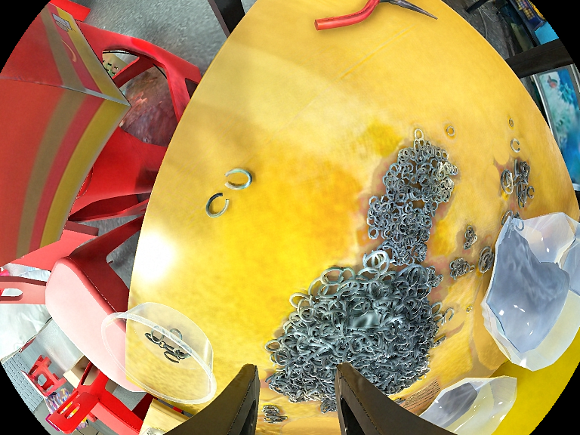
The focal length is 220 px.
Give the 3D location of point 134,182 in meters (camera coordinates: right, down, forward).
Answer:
(-0.235, -0.053, 0.276)

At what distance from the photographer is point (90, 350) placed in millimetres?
363

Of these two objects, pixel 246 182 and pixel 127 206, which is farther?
pixel 127 206

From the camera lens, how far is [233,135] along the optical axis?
0.138 m

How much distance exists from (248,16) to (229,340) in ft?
0.882

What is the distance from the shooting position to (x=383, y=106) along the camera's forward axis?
5.25 inches

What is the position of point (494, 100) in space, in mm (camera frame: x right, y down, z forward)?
(193, -110, 126)

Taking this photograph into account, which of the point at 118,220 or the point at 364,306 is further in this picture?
the point at 118,220

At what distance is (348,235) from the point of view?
0.504 ft

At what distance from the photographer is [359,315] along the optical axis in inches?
6.19

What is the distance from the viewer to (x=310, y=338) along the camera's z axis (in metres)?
0.156

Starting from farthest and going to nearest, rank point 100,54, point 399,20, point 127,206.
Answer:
point 127,206 > point 100,54 > point 399,20

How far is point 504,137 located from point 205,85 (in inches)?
10.45

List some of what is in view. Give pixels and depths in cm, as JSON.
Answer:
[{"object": "red handled pliers", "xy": [325, 22], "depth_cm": 11.1}]

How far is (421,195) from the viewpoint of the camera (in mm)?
142

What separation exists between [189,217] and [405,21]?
23.4 cm

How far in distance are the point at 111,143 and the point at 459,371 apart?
583 mm

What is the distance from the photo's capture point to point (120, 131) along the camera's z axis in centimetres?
23.6
